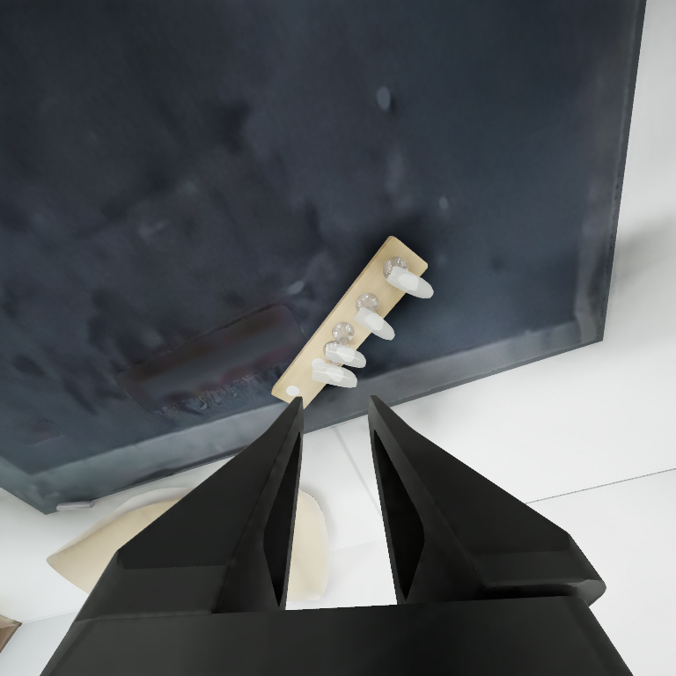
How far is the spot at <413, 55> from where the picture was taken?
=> ~9.7 cm
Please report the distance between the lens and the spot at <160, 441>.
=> ~18.6 cm
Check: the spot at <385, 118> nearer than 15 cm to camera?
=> Yes
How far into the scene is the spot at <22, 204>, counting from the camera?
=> ~11.5 cm
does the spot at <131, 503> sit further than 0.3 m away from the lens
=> No
